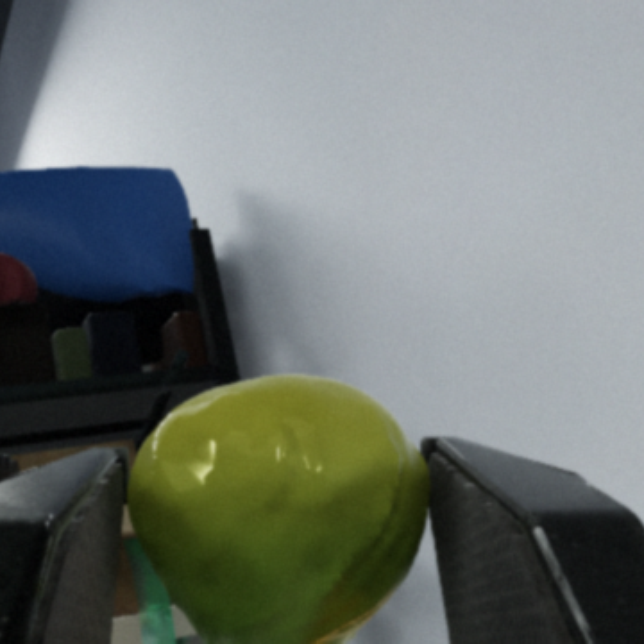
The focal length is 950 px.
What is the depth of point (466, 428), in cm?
120.4
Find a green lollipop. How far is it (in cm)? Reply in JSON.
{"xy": [303, 542], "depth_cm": 7.3}
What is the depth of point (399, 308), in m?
1.319
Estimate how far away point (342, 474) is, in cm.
7.3
